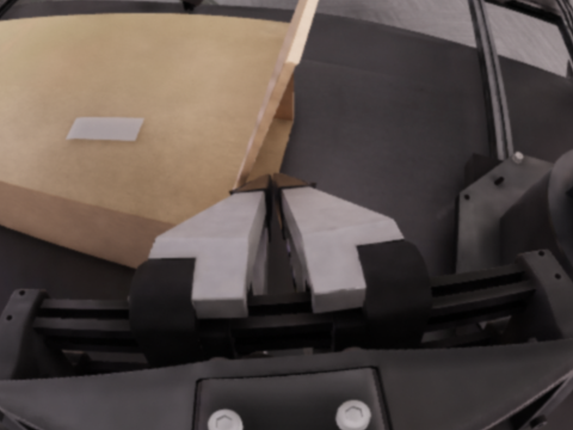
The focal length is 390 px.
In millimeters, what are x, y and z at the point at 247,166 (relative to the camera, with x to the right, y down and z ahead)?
(-14, -17, 137)

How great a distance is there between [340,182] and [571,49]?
18.21 inches

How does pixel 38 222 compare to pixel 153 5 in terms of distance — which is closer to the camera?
pixel 38 222

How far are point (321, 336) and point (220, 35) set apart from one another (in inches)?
10.10

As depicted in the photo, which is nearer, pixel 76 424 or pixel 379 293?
pixel 76 424

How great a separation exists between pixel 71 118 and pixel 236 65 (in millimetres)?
124

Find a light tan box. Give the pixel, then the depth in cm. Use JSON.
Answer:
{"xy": [188, 154], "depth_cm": 22.4}

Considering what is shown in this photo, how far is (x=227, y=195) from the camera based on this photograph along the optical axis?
212mm

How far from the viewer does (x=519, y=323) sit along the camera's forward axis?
0.303 feet

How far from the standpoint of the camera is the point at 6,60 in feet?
0.92

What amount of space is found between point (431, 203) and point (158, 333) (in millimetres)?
315

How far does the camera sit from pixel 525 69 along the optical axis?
1.432 ft

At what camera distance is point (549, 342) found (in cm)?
6.7

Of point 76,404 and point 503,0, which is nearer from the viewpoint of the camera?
point 76,404

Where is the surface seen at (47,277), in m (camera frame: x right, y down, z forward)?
(-0.223, 0.061, 0.316)

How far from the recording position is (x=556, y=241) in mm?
205

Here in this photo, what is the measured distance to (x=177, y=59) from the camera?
264 millimetres

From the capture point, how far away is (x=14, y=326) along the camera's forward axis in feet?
0.26
